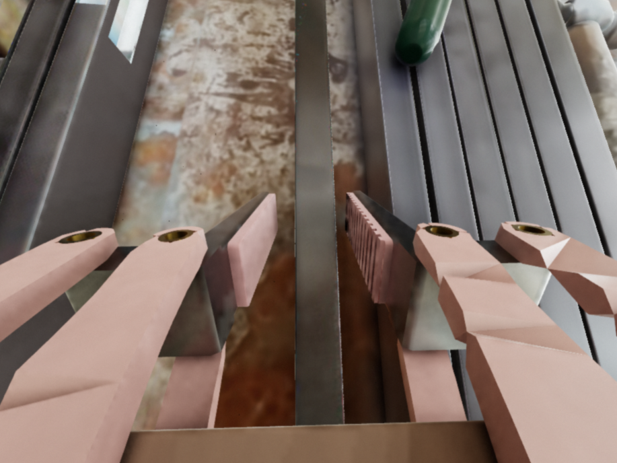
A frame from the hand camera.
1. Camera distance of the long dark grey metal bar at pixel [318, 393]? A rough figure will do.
0.09m
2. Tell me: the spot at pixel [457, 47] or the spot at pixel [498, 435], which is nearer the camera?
the spot at pixel [498, 435]
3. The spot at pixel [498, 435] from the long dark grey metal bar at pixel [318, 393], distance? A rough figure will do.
0.08m
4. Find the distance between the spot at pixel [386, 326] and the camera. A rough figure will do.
0.11m
